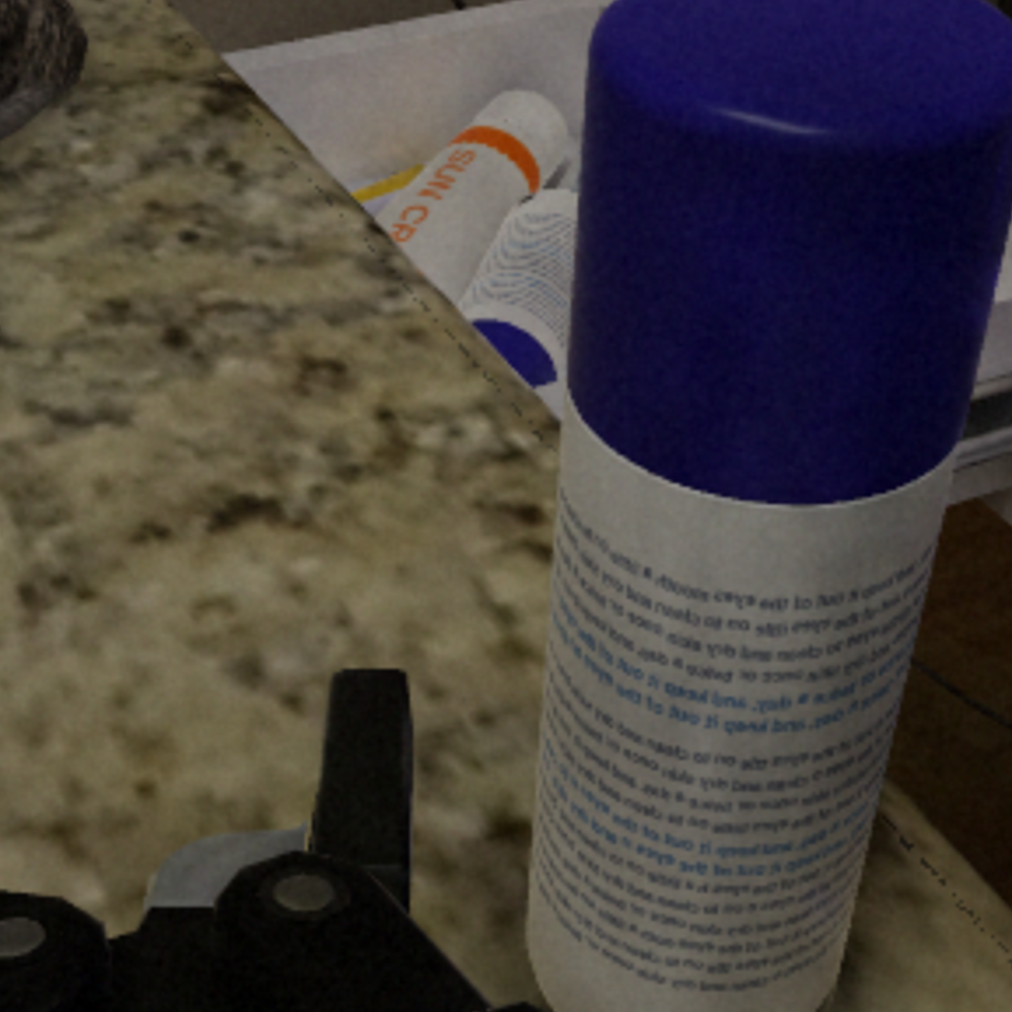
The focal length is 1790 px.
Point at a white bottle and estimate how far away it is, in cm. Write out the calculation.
Location: (719, 789)
Opposite edges: (543, 714), (882, 774)
Apparent span = √((882 - 543)² + (774 - 714)²) = 344 px
Physical span ≈ 3.4 cm
Depth = focal length × physical span / apparent span = 1790 × 3.4 / 344 = 17.7 cm
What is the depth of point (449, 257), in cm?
57.0
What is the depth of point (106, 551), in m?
0.28
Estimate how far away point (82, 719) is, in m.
0.25
